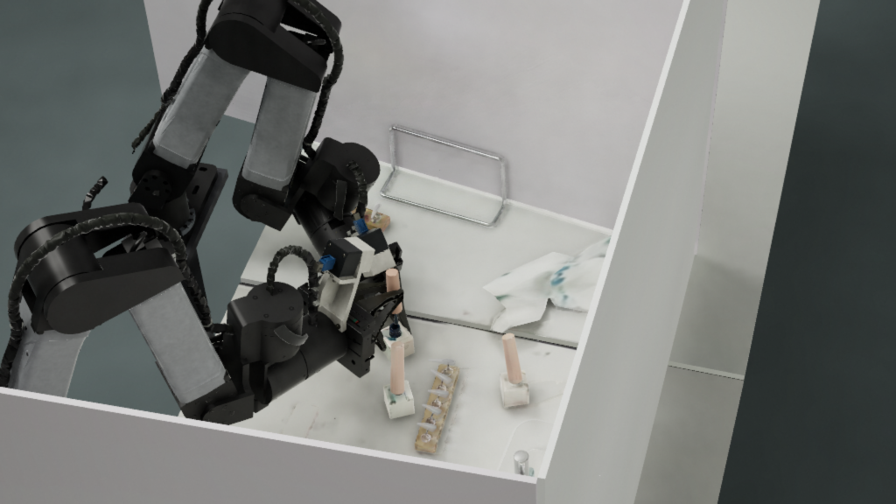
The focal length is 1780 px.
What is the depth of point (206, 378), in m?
1.729
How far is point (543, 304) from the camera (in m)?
2.019
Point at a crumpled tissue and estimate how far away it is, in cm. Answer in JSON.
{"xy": [518, 310], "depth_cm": 200.2}
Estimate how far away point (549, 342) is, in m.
2.006
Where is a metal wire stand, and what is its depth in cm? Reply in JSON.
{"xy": [402, 130], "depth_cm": 211.5}
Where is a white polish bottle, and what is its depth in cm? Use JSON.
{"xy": [395, 402], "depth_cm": 191.1}
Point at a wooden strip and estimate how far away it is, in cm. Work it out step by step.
Location: (444, 388)
Edges: (427, 452), (445, 358)
Apparent size = sqrt((445 - 427)**2 + (452 - 358)**2) = 96 px
Actual size ~ 10.9 cm
Distance from the camera = focal length * actual size / apparent size = 1780 * 10.9 / 96 = 202.1 cm
